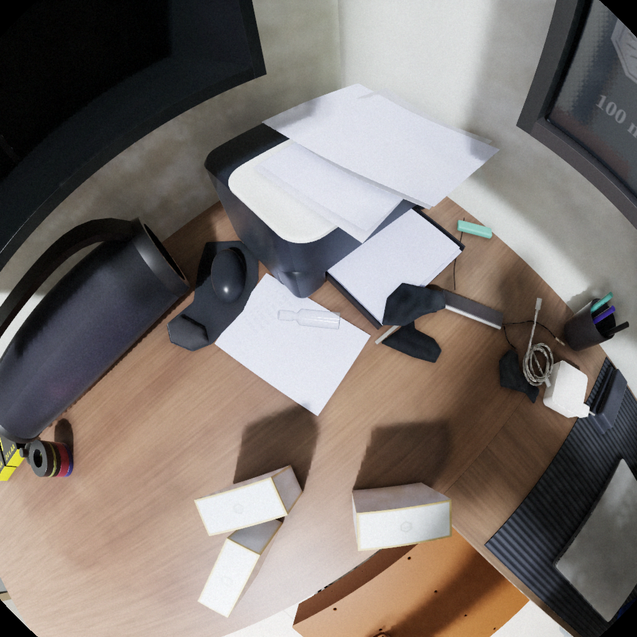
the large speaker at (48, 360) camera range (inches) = 12.0
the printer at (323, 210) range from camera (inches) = 11.6
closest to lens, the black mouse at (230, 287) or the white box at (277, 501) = white box
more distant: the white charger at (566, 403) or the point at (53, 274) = point at (53, 274)
